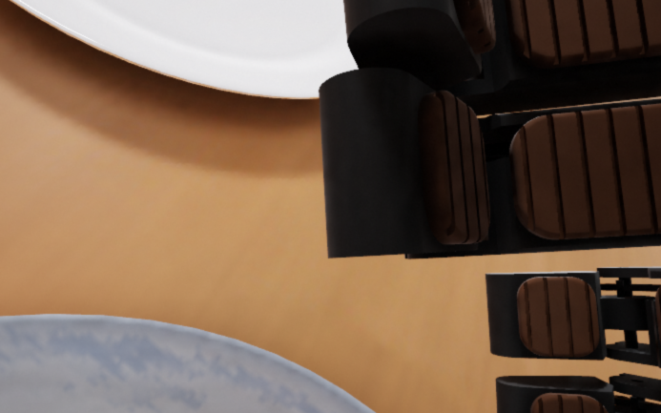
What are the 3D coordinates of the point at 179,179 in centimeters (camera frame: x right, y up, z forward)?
(-5.6, 1.0, 16.2)

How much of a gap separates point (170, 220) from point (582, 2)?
0.13 m

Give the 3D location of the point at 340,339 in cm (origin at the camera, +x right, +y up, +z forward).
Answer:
(0.4, -4.7, 15.5)

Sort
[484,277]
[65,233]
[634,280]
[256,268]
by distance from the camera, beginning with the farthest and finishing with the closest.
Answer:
1. [634,280]
2. [484,277]
3. [256,268]
4. [65,233]

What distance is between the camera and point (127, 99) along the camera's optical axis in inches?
6.78

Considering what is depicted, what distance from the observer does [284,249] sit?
0.17 meters

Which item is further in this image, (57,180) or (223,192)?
(223,192)

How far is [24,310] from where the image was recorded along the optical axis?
0.12 metres

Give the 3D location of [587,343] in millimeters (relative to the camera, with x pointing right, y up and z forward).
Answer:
(56, -30, 95)

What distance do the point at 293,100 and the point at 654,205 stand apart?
0.17m

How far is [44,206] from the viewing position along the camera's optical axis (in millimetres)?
137

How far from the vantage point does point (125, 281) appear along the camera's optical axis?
13.5 cm

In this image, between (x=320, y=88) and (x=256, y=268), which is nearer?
(x=320, y=88)

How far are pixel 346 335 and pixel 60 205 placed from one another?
0.344 ft

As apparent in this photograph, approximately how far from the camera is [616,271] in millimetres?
101

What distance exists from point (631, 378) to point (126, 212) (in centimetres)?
15.3

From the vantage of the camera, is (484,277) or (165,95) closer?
(165,95)

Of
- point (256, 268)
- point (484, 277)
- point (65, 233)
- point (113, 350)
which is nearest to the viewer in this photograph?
point (113, 350)

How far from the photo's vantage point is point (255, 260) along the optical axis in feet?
0.52

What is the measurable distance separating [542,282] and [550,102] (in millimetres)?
45

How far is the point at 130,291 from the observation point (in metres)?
0.13

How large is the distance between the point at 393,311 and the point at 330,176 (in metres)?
0.13

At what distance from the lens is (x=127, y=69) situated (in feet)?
0.59
